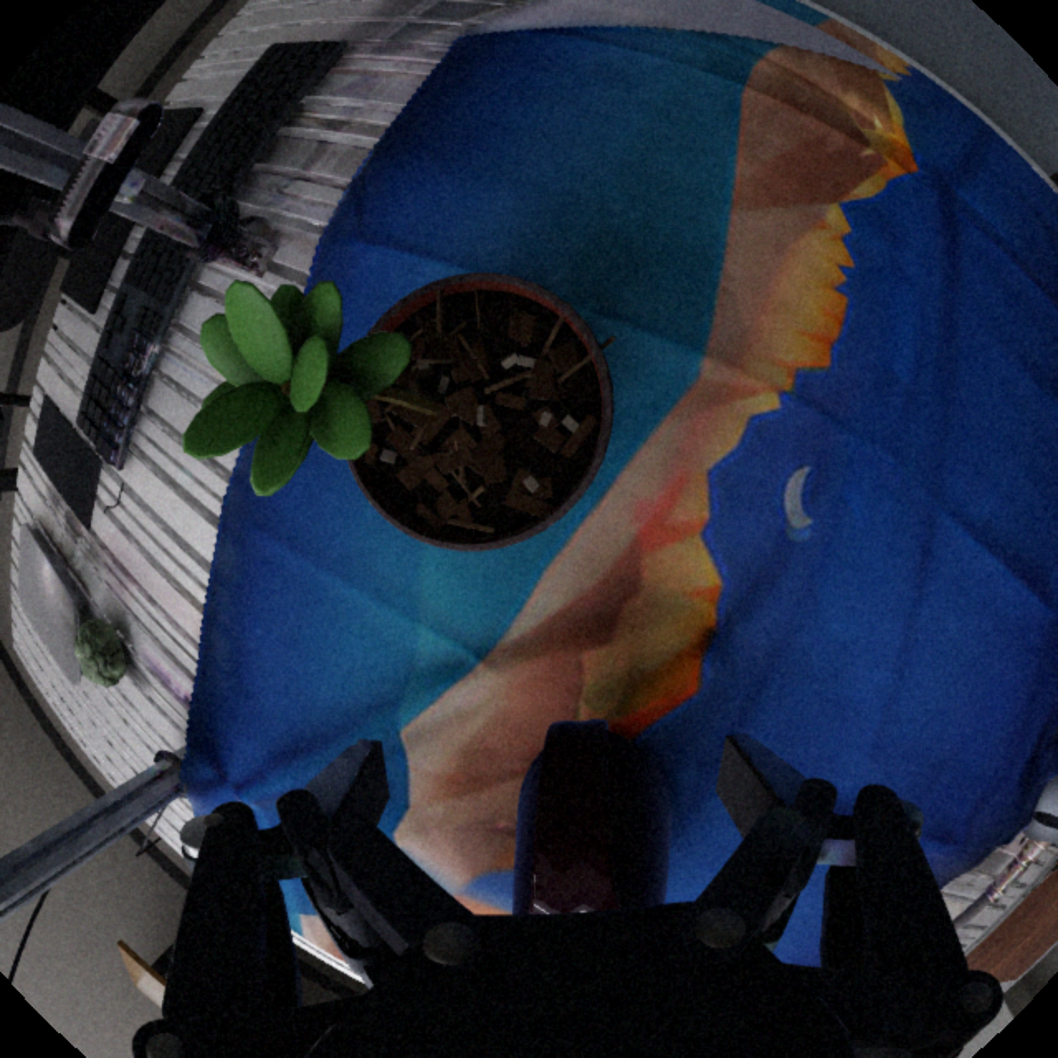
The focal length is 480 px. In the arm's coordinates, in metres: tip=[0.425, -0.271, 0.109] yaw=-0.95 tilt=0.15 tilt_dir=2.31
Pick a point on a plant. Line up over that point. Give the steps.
Plant: at (486, 424)
Where the gripper would land: (578, 607)
Gap right in the image ~ -0.033 m
Gap up in the image ~ 0.098 m
Image right, in the arm's axes = (cos(yaw), sin(yaw)) = (cos(-0.95), sin(-0.95)) = (0.582, -0.813)
Image up, in the arm's axes = (-sin(yaw), cos(yaw)) = (0.813, 0.582)
Move = gap right * image right + gap up * image up = -0.033 * (0.582, -0.813) + 0.098 * (0.813, 0.582) = (0.060, 0.084) m
Goal = tip + move = (0.425, -0.271) + (0.060, 0.084) = (0.485, -0.187) m
Distance to move = sqrt(0.060**2 + 0.084**2) = 0.103 m
Lined up to begin with (within 0.02 m)? 0.103 >= 0.02, so no
